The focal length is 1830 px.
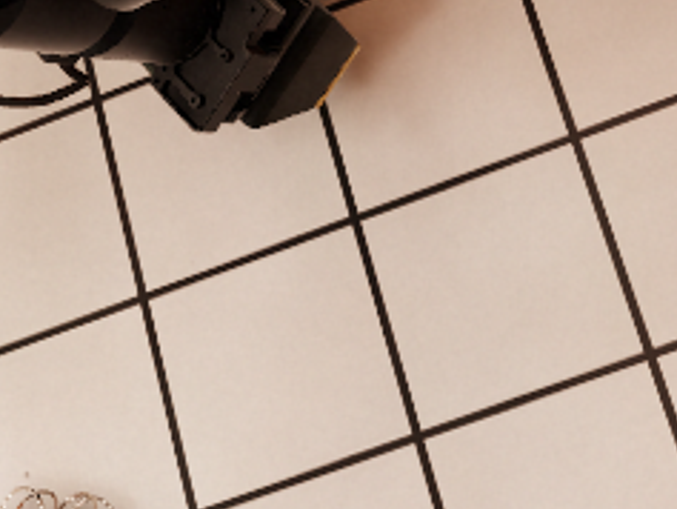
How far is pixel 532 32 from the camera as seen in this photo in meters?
0.79

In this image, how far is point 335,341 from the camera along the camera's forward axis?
772 millimetres

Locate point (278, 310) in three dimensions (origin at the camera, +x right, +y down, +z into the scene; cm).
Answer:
(-2.5, 2.4, 78.4)

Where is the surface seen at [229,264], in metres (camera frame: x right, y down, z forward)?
(-0.047, 0.004, 0.797)

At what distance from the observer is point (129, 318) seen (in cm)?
80.4

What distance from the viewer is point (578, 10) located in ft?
2.57

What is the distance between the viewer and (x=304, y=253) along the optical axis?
788 mm

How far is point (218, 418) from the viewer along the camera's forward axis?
2.554ft

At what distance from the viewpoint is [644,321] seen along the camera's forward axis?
735 mm

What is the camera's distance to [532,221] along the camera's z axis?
2.498 feet

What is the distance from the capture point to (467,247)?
2.516 feet
